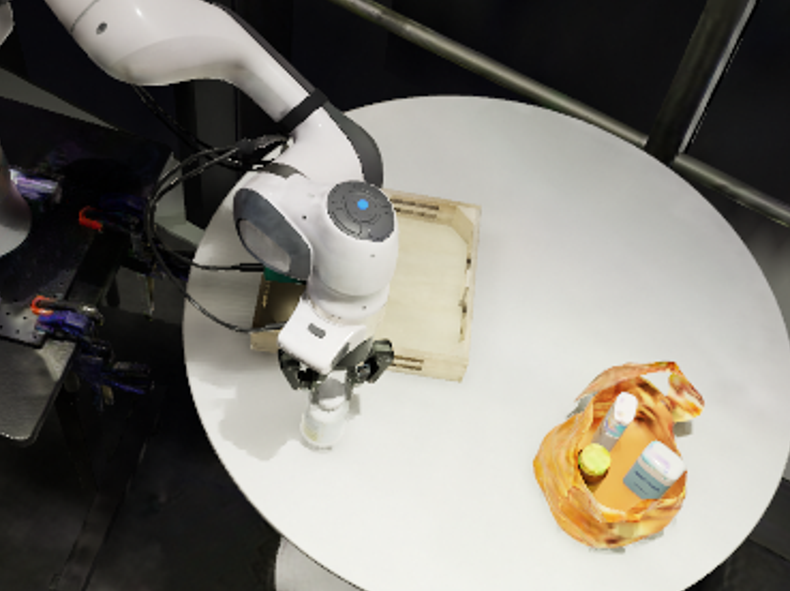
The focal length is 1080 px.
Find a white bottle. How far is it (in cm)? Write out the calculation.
Pixel: (324, 429)
Edge pixels: (302, 418), (344, 425)
Size in the image = √((344 − 302)² + (425 − 418)²) = 43 px
True size ≈ 5.5 cm
Depth = focal length × true size ÷ size in the image = 1080 × 5.5 ÷ 43 = 138.1 cm
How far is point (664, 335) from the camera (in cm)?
163.4
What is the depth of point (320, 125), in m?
1.135
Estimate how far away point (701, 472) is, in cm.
153.3
